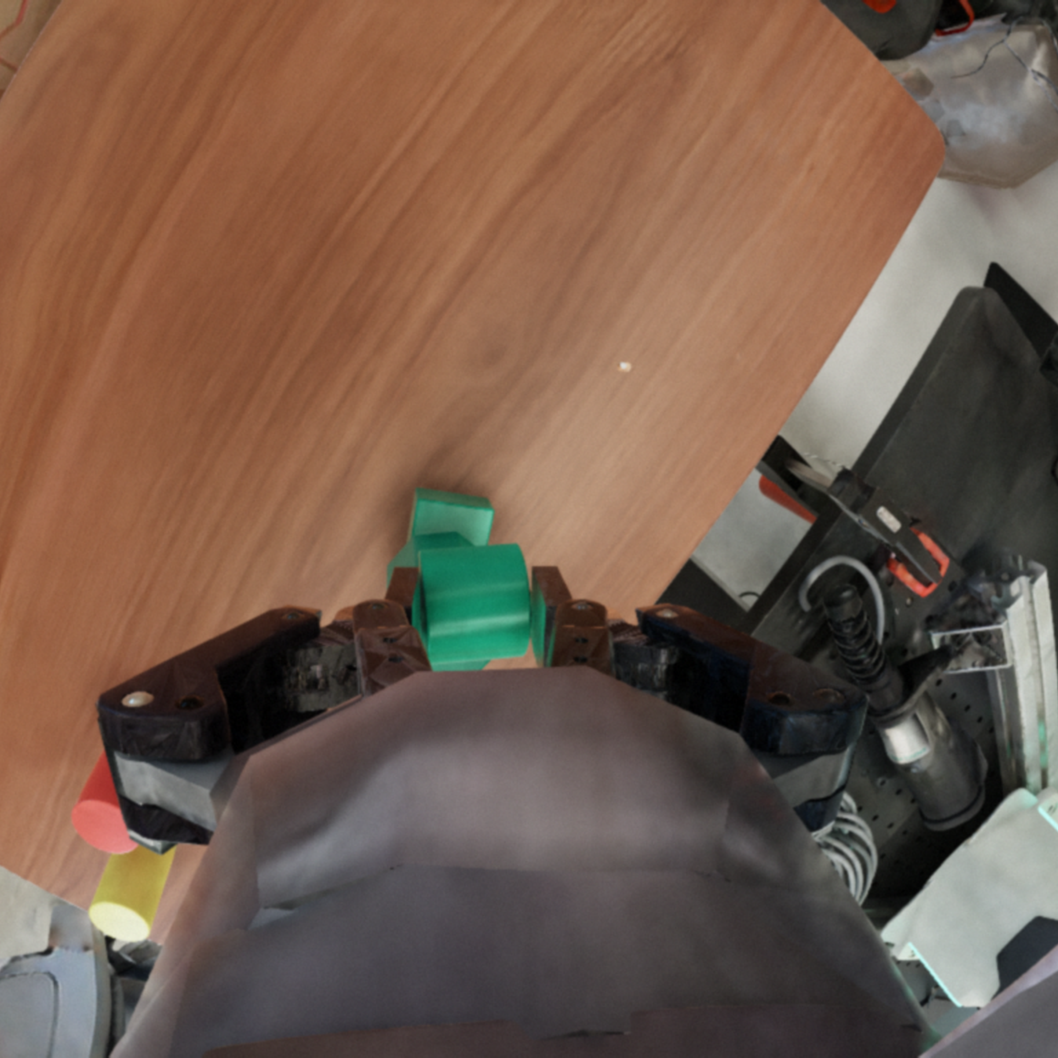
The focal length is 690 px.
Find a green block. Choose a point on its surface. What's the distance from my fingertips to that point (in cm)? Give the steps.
Where the fingertips would meet: pixel (474, 599), depth ≈ 20.1 cm
Green block: pixel (473, 510), depth ≈ 24.5 cm
Ahead = object depth − fingertip depth = 24.5 − 20.1 = 4.4 cm
Right of the fingertips ≈ 0.1 cm
Down from the fingertips ≈ -2.7 cm
Straight-line distance = √(ahead² + right² + down²) = √(4.4² + 0.1² + (-2.7)²) = 5.2 cm
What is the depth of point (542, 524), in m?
0.267
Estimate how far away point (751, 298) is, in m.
0.242
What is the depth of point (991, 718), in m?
0.383
